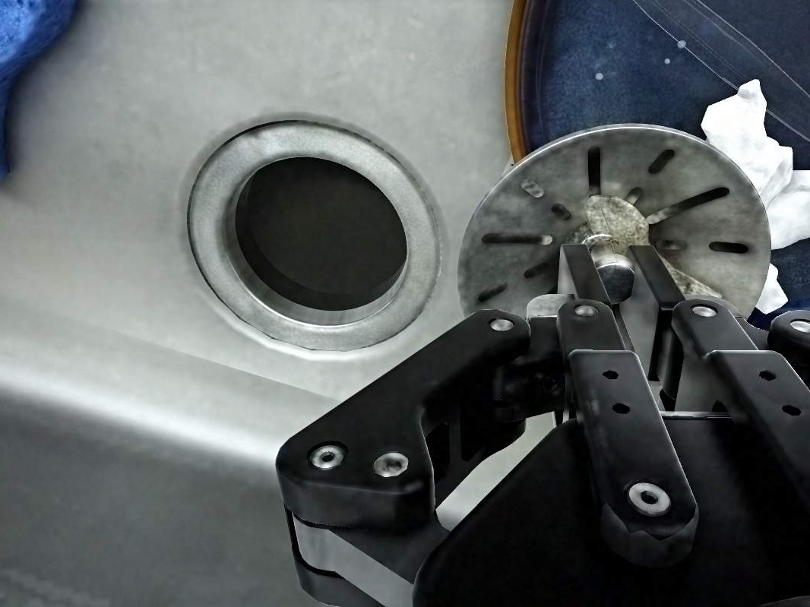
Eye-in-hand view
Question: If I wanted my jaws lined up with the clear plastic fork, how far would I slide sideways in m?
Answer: right: 0.072

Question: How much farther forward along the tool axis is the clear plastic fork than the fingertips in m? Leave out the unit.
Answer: 0.058

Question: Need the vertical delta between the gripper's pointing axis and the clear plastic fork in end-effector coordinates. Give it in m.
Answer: up: 0.037

